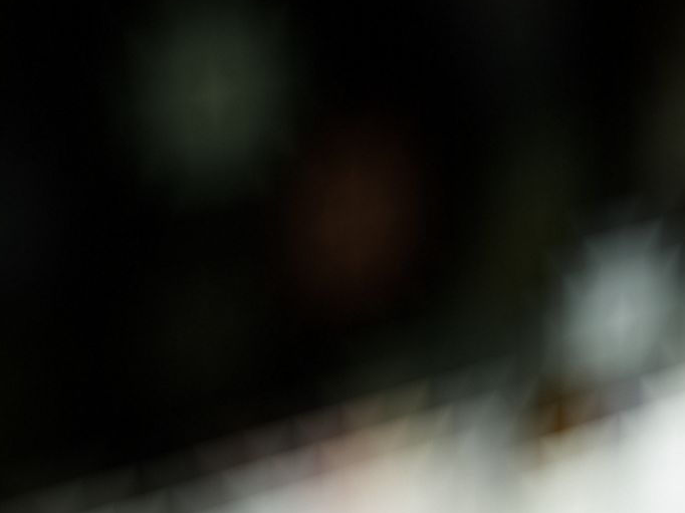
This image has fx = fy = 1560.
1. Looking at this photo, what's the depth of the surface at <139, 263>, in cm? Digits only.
102.2
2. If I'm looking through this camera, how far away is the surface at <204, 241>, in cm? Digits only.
103.8
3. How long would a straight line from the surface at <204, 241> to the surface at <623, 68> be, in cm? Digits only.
34.3
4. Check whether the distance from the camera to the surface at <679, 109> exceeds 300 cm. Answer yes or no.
no
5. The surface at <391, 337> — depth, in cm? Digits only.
113.5
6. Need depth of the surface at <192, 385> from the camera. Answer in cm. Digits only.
107.2
